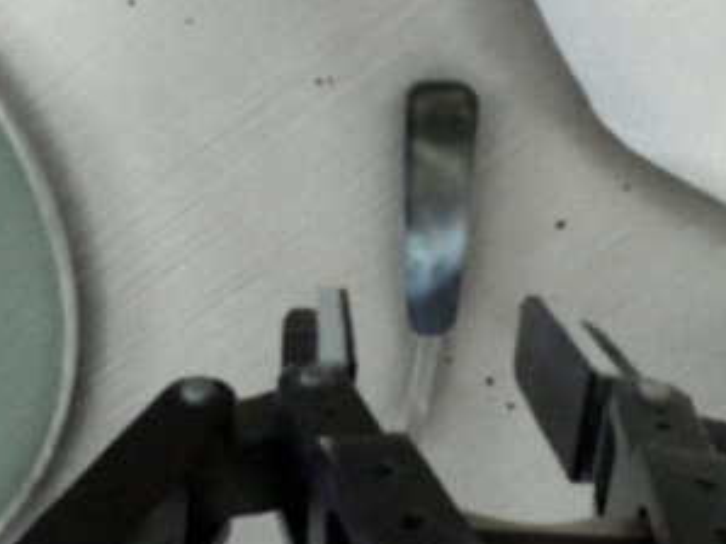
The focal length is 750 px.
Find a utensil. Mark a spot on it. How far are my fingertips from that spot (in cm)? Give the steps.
Where the fingertips would meet: pixel (429, 322), depth ~ 16.9 cm
Utensil: pixel (433, 263), depth ~ 21.2 cm
Forward = object depth - fingertip depth = 21.2 - 16.9 = 4.3 cm
Right of the fingertips ~ 1.0 cm
Down from the fingertips ~ -0.9 cm
Distance = sqrt(forward**2 + right**2 + down**2) = sqrt(4.3**2 + 1.0**2 + (-0.9)**2) = 4.5 cm
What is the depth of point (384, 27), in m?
0.209
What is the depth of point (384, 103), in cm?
21.5
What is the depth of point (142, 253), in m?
0.229
